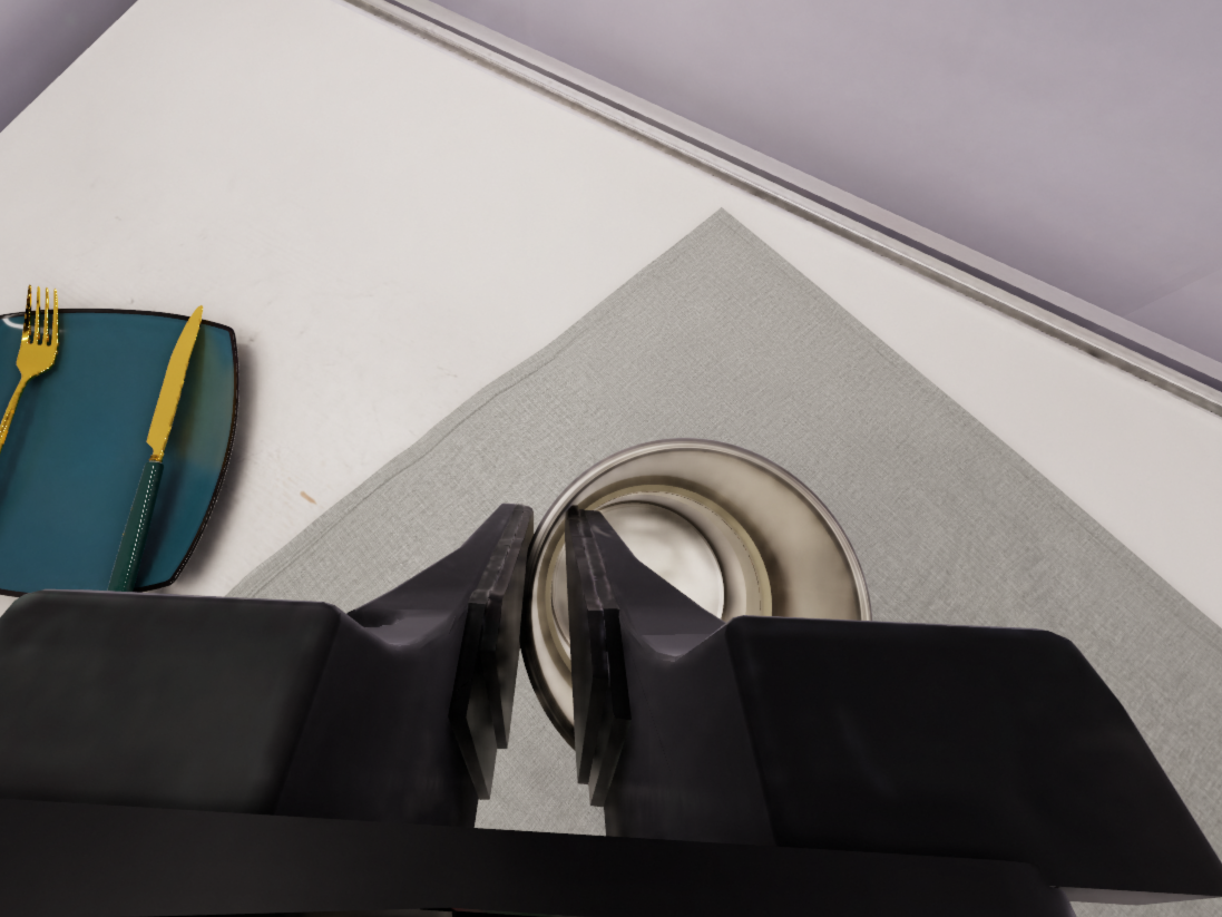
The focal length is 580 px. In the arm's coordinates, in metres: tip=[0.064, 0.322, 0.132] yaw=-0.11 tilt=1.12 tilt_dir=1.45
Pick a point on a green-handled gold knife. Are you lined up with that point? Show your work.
Green-handled gold knife: at (140, 503)
Going straight down, the gripper lands at: (546, 563)
Error right in the picture ≈ -0.243 m
Error up in the picture ≈ 0.023 m
Picture right, in the arm's axes = (cos(yaw), sin(yaw)) = (cos(-0.11), sin(-0.11)) = (0.994, -0.110)
Picture up, in the arm's axes = (-sin(yaw), cos(yaw)) = (0.110, 0.994)
Move = error right × picture right + error up × picture up = -0.243 × (0.994, -0.110) + 0.023 × (0.110, 0.994) = (-0.239, 0.050) m
Goal = tip + move = (0.064, 0.322) + (-0.239, 0.050) = (-0.175, 0.372) m
Distance to move = √((-0.239)² + 0.050²) = 0.244 m
Lined up (within 0.02 m)? 0.244 ≥ 0.02, so no
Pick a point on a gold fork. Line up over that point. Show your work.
Gold fork: at (33, 358)
Going straight down, the gripper lands at: (546, 563)
Error right in the picture ≈ -0.350 m
Error up in the picture ≈ 0.119 m
Picture right, in the arm's axes = (cos(yaw), sin(yaw)) = (cos(-0.11), sin(-0.11)) = (0.994, -0.110)
Picture up, in the arm's axes = (-sin(yaw), cos(yaw)) = (0.110, 0.994)
Move = error right × picture right + error up × picture up = -0.350 × (0.994, -0.110) + 0.119 × (0.110, 0.994) = (-0.335, 0.157) m
Goal = tip + move = (0.064, 0.322) + (-0.335, 0.157) = (-0.271, 0.479) m
Distance to move = √((-0.335)² + 0.157²) = 0.370 m
Already lined up (within 0.02 m)? 0.370 ≥ 0.02, so no
